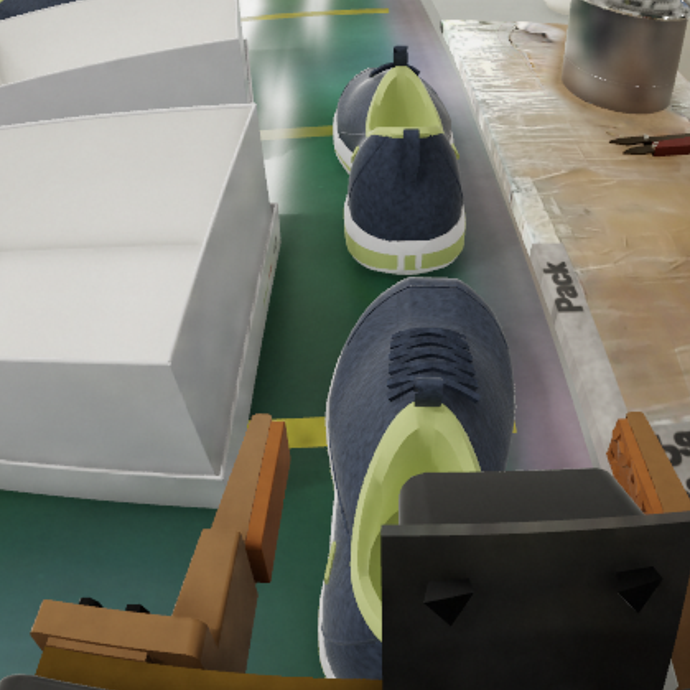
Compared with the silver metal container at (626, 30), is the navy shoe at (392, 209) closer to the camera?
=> Yes
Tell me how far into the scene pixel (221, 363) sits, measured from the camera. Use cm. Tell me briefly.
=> Approximately 33.9 centimeters.
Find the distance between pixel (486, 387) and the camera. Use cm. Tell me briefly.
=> About 29.1 centimeters from the camera.
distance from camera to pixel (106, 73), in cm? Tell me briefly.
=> Estimated at 48.8 centimeters.
